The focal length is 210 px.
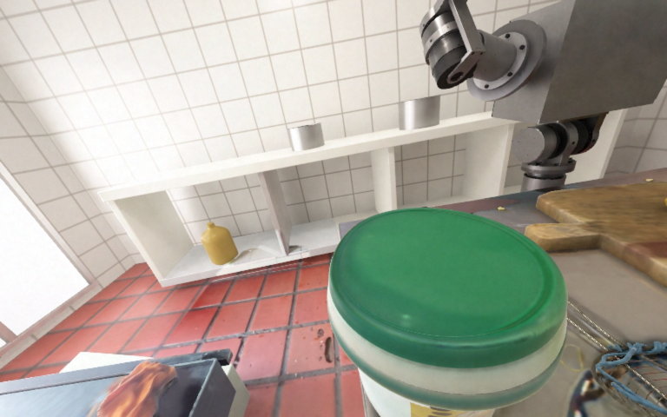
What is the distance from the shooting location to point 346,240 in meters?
0.187

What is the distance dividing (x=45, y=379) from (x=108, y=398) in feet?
1.073

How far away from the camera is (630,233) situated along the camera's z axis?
11.65 inches

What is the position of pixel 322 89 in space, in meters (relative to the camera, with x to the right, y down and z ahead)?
(-0.090, -0.989, 1.737)

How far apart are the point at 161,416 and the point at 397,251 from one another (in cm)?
68.8

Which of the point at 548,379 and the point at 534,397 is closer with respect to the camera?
the point at 548,379

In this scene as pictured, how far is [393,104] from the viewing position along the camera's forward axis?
1.807 m

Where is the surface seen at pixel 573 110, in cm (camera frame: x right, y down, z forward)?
(60.1, -24.5, 52.5)

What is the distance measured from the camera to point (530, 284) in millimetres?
117

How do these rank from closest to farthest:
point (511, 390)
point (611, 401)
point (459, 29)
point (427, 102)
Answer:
point (511, 390), point (611, 401), point (459, 29), point (427, 102)

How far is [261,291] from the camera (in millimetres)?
1600

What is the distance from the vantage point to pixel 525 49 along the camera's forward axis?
1.538 feet

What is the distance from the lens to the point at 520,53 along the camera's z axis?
0.476 meters

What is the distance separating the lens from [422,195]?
215.7cm

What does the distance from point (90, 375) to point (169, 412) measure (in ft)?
1.126

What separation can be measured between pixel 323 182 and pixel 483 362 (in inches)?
78.50

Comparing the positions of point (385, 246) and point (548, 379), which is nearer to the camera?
point (548, 379)
